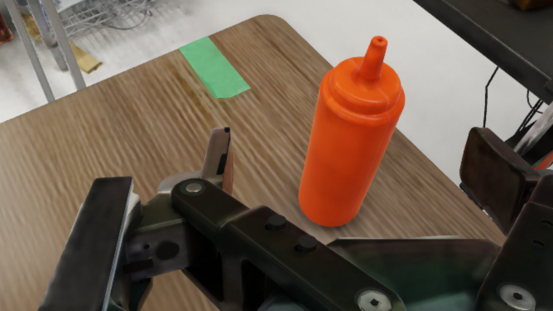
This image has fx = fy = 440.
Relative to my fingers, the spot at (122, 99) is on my left.
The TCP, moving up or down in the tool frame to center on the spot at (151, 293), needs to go 0.09 meters down.
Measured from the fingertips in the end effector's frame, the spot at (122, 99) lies 0.12 meters left, 0.03 meters down and 0.11 meters forward.
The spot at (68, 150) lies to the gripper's left.
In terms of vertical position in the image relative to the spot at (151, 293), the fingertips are further up.
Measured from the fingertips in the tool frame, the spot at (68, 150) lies 0.15 meters left, 0.05 meters down and 0.08 meters forward.
